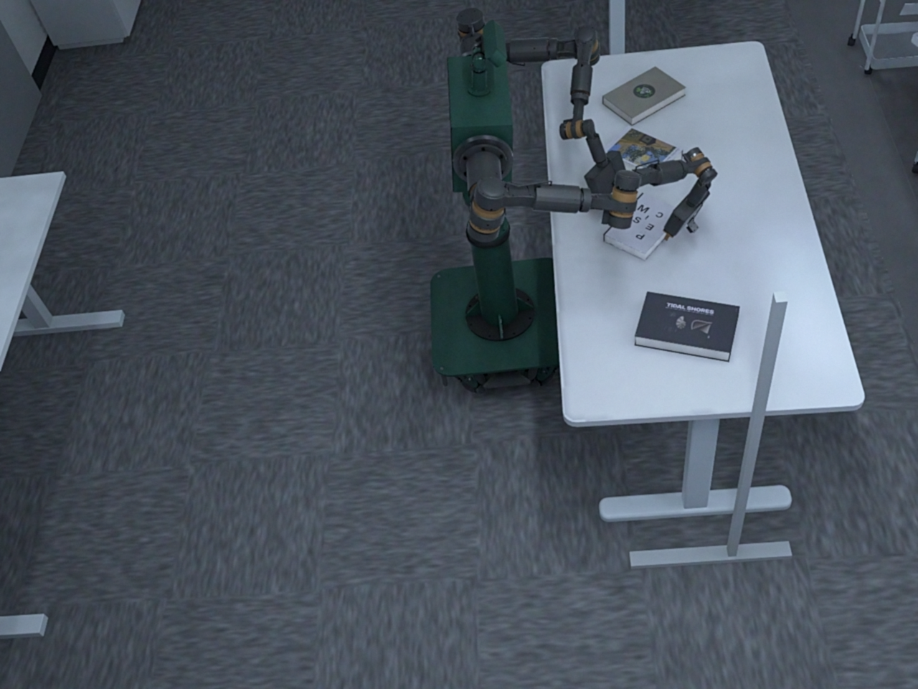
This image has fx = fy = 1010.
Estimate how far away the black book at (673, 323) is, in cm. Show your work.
Real size ≈ 26.6 cm
Edge pixels: (639, 317), (734, 334)
Size in the image = √((734 - 639)² + (334 - 317)²) = 97 px
Depth = focal length × real size / size in the image = 1010 × 26.6 / 97 = 277.0 cm
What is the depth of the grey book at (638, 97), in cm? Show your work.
Real size ≈ 24.5 cm
Edge pixels: (614, 112), (673, 78)
Size in the image = √((673 - 614)² + (112 - 78)²) = 68 px
Depth = focal length × real size / size in the image = 1010 × 24.5 / 68 = 363.9 cm
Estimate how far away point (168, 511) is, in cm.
356.7
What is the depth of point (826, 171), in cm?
419.3
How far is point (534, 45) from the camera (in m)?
3.131
